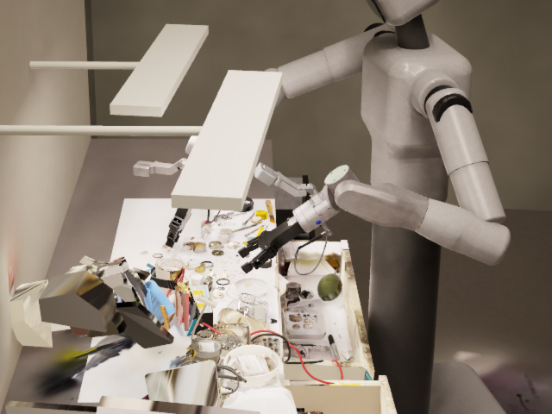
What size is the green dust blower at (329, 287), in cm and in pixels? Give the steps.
Physical size: about 6.5 cm
Edges: (324, 276), (335, 298)
Size in the image = sqrt((335 - 324)^2 + (298 - 276)^2) = 25 px
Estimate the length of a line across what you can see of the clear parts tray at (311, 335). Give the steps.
Physical size: about 9.9 cm
Edges: (284, 324), (325, 324)
Size in the image = 325 - 284 = 41 px
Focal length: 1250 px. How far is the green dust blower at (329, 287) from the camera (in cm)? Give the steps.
Distance from the camera = focal length * physical size / size in the image = 1250 * 6.5 / 25 = 325.0 cm
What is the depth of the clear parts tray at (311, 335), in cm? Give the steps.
Distance from the camera = focal length * physical size / size in the image = 1250 * 9.9 / 41 = 301.8 cm
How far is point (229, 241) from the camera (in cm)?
305.6
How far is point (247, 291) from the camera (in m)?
2.811
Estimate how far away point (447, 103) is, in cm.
262.7
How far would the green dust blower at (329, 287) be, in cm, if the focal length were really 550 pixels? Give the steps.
Distance from the camera = focal length * physical size / size in the image = 550 * 6.5 / 25 = 143.0 cm
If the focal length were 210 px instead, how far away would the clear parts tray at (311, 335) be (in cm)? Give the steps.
Distance from the camera = focal length * physical size / size in the image = 210 * 9.9 / 41 = 50.7 cm
